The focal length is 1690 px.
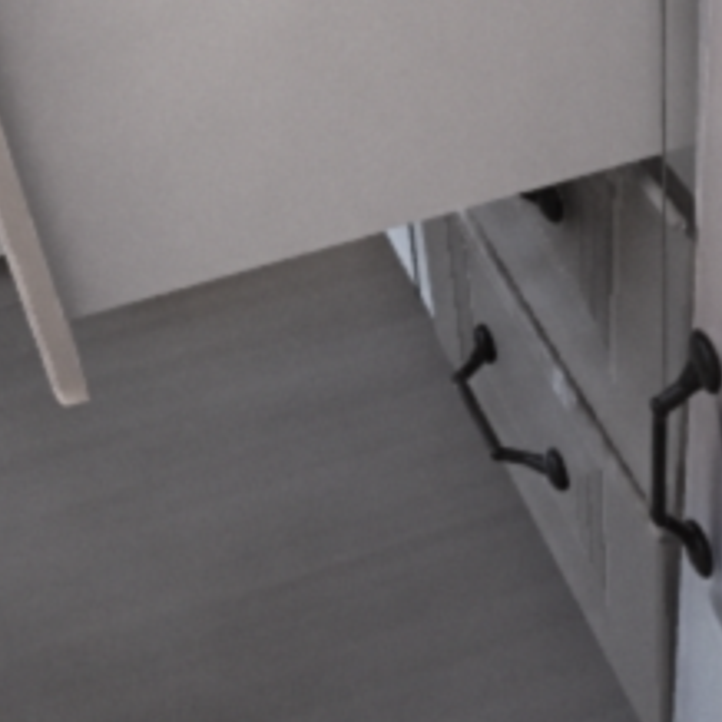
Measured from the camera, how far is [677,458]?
0.740m

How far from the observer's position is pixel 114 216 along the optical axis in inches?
23.07

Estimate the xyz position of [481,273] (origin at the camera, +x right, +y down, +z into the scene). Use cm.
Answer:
(7.2, -5.2, 100.1)

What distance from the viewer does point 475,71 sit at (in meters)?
0.590

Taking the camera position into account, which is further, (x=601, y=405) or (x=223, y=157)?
(x=601, y=405)

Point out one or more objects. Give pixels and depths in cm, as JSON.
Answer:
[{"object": "drawer", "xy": [607, 571], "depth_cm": 90.6}]

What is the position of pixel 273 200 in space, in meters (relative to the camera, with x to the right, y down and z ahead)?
(-0.031, -0.057, 0.601)

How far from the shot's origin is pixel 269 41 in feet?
1.833

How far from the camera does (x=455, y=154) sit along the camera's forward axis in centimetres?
61.1

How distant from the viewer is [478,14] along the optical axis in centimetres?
57.5

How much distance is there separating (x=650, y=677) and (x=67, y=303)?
1.338 ft

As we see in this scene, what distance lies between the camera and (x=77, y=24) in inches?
21.07

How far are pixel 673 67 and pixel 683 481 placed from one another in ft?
0.697

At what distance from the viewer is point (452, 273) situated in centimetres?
106.7

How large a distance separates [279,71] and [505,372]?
45.6 cm

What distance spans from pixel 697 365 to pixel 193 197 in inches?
7.95
